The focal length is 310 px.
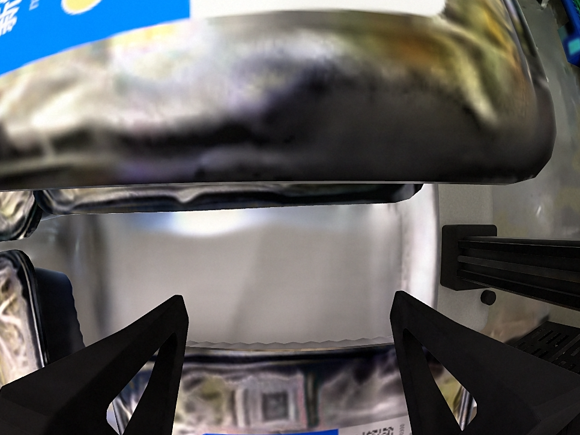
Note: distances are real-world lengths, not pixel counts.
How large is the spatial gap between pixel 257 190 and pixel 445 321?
0.080 metres

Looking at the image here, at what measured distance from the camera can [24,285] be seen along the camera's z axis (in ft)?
0.404

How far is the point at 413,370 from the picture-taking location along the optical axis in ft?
0.302

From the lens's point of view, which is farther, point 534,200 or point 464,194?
point 534,200

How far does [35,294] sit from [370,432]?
7.07 inches

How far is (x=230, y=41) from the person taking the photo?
3.8 centimetres

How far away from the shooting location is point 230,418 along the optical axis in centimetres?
11.2

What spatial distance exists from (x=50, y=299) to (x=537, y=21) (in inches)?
75.40

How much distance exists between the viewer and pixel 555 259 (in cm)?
35.7

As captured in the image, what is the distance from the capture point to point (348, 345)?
0.538ft

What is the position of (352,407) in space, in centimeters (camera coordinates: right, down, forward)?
(2.6, 8.0, 11.4)

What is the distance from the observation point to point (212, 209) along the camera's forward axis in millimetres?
118

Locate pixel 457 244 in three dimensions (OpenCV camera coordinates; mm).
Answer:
(393, 63, 661)

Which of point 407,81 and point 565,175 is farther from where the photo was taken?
point 565,175

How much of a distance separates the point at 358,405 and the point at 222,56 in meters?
0.132

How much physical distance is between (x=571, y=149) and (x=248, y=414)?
1578 mm

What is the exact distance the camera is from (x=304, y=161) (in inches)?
1.75

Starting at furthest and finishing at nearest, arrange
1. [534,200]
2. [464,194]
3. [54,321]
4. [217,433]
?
1. [534,200]
2. [464,194]
3. [54,321]
4. [217,433]

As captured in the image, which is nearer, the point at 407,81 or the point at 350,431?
the point at 407,81

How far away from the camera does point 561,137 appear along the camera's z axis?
96.7 cm

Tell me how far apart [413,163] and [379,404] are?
0.114 m

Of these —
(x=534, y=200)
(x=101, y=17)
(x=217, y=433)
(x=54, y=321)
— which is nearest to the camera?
(x=101, y=17)

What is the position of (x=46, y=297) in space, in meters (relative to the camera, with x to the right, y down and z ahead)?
(-0.146, 0.049, 0.144)
